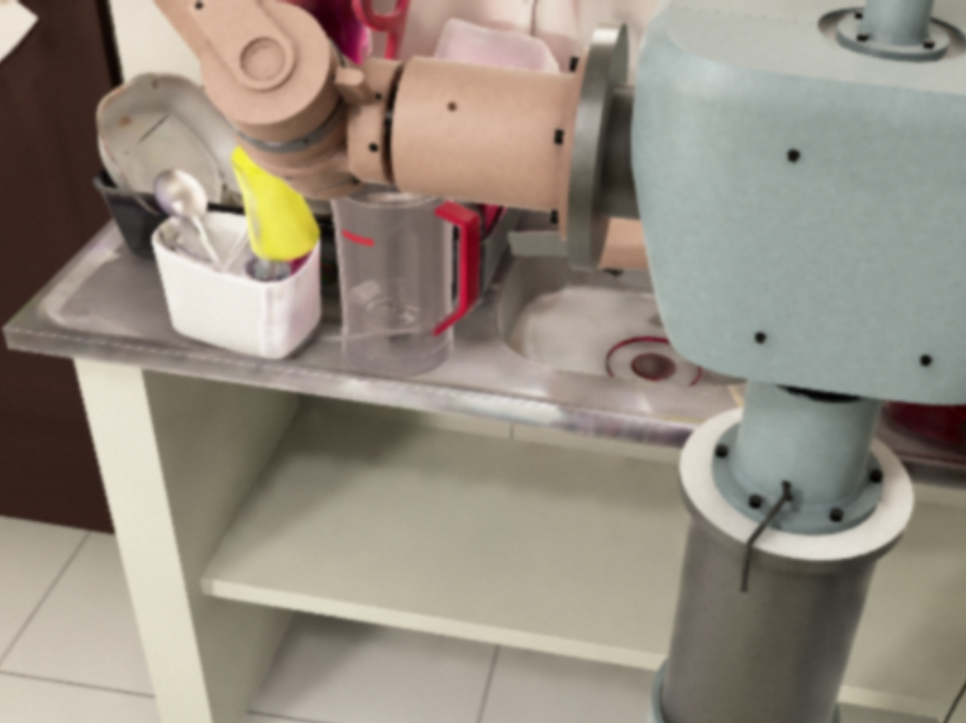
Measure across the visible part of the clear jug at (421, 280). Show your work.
True span ≈ 15.7 cm
Endpoints: (340, 280), (479, 280)
Span in pixels = 479 - 340 = 139 px
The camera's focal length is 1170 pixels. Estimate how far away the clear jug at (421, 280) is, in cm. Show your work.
Depth = focal length * true span / span in pixels = 1170 * 15.7 / 139 = 132.2 cm
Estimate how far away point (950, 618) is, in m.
1.76
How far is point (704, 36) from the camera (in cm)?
69.8
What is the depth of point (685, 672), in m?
1.02
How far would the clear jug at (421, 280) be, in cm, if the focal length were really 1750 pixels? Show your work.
Depth = focal length * true span / span in pixels = 1750 * 15.7 / 139 = 197.7 cm
